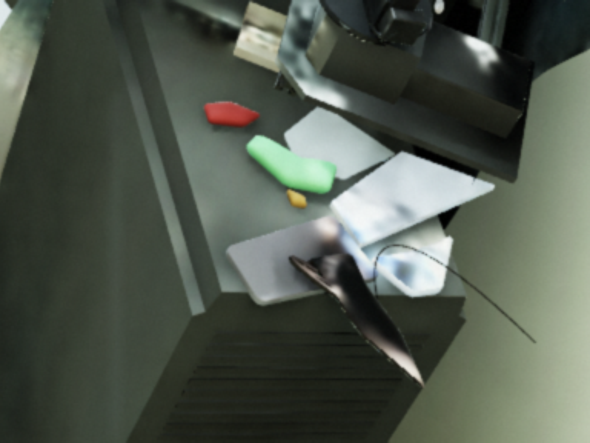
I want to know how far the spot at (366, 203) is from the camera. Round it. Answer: 2.5 meters
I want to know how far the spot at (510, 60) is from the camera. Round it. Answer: 2.3 meters
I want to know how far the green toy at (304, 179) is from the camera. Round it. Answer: 2.4 meters
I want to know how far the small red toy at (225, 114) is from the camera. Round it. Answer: 2.5 meters
